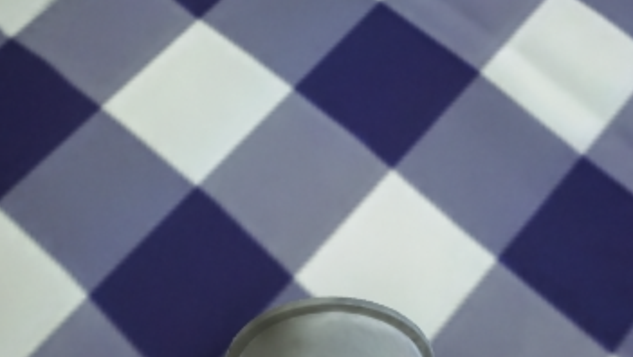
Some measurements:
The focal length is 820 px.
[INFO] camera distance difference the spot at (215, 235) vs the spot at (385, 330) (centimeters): 7
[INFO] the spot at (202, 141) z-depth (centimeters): 25
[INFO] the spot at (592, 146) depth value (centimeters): 25
